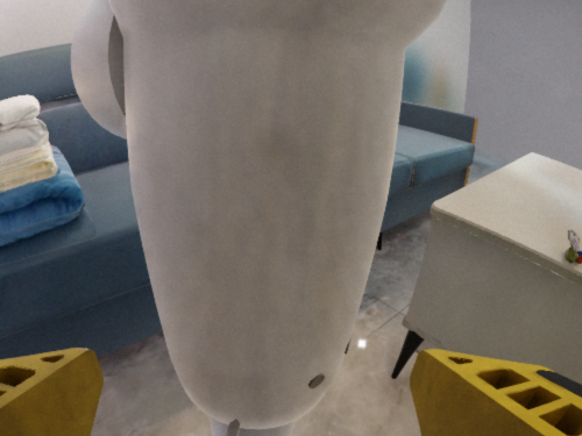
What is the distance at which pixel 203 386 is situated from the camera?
83 mm

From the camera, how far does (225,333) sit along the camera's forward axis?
0.228 ft

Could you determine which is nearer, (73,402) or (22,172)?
(73,402)

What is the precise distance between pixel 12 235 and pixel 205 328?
69.5 centimetres

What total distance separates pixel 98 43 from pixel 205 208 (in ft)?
0.156

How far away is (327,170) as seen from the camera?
5.6 cm

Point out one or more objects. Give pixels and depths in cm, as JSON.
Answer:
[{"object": "folded white quilt", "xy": [12, 129], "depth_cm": 48.5}, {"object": "folded blue blanket", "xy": [34, 231], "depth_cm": 54.7}]

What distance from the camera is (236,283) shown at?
0.063m

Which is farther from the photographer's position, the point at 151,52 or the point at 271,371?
the point at 271,371

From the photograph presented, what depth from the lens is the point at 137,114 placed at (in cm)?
6.0

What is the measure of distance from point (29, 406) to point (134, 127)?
0.064 metres

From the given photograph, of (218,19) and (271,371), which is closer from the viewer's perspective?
(218,19)

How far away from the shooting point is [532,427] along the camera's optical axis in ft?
0.140

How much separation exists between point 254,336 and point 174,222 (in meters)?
0.029

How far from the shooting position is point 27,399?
49 mm

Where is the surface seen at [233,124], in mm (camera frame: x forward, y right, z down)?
(51, -9, -14)

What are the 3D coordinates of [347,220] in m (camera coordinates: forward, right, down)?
(0.063, 0.010, 0.000)

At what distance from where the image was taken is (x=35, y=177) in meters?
0.540
